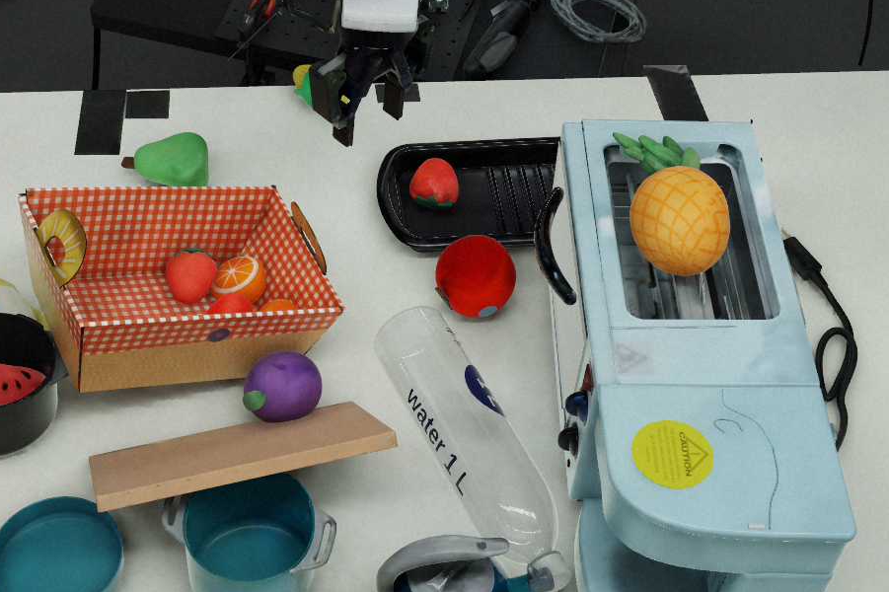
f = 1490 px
Exceeds 0.16 meters in width: the clear plastic bottle @ <457, 443>?
no
Which is the closer of the two, the pineapple plush @ <698, 235> or the black power plug?
the pineapple plush
how far away is the pineapple plush @ <698, 235> from the teal frying pan @ <43, 581>
0.63 meters
How far do you reckon the black power plug @ <808, 262> is from the clear plastic bottle @ <457, 443>?
0.46 meters
